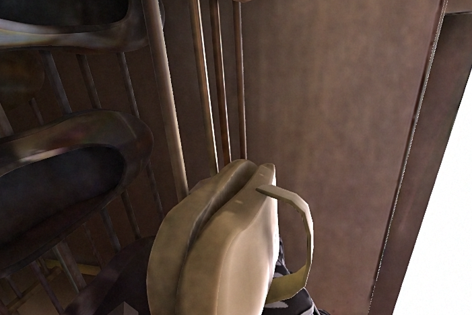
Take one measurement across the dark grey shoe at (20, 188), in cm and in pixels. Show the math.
True span ≈ 9.1 cm
Edges: (6, 136), (39, 257)
Span in the image = sqrt((39 - 6)^2 + (257 - 136)^2) = 125 px
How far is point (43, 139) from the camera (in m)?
0.183
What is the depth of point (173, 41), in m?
0.332
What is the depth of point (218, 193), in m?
0.164
